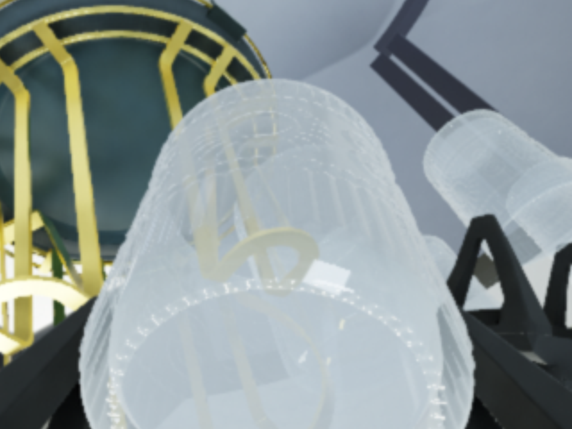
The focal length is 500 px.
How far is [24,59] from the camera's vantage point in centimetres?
21.7

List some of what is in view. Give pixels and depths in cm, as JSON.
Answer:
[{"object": "gold cup rack", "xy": [86, 288], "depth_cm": 15.6}, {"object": "clear glass", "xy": [342, 329], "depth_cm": 8.2}]

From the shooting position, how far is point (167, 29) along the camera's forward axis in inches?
9.69

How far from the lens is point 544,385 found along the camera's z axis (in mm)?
80

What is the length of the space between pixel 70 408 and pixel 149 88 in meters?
0.210

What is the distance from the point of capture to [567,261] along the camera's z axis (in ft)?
1.260

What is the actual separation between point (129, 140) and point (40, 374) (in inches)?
9.11

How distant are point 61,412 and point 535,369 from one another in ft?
0.279

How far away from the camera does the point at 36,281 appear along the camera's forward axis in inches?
5.14

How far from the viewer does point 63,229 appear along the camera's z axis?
1.030 ft

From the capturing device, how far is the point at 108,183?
304 mm

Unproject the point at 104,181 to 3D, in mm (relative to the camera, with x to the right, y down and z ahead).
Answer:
(-116, -24, 302)

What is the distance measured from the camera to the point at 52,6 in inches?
8.69

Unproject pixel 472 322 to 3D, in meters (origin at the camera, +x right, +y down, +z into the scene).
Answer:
(0.034, 0.020, 0.100)
